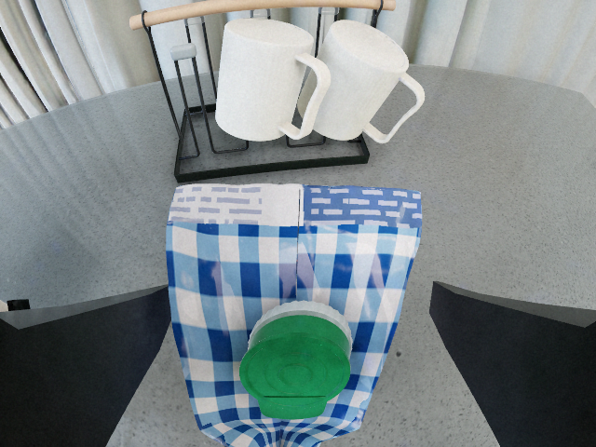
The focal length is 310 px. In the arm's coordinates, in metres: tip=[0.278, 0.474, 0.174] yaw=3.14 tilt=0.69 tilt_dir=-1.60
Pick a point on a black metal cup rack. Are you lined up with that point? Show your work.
Black metal cup rack: pixel (173, 13)
Going straight down, the gripper lands at: (295, 362)
Error right in the picture ≈ -0.111 m
Error up in the picture ≈ 0.251 m
Picture right, in the arm's axes = (cos(yaw), sin(yaw)) = (cos(3.14), sin(3.14)) = (-1.000, 0.002)
Picture up, in the arm's axes = (-sin(yaw), cos(yaw)) = (-0.002, -1.000)
Move = error right × picture right + error up × picture up = -0.111 × (-1.000, 0.002) + 0.251 × (-0.002, -1.000) = (0.110, -0.251) m
New position = tip + move = (0.278, 0.474) + (0.110, -0.251) = (0.388, 0.223) m
Length of the move = √(0.110² + (-0.251)²) = 0.274 m
Lined up (within 0.02 m)? 0.274 ≥ 0.02, so no
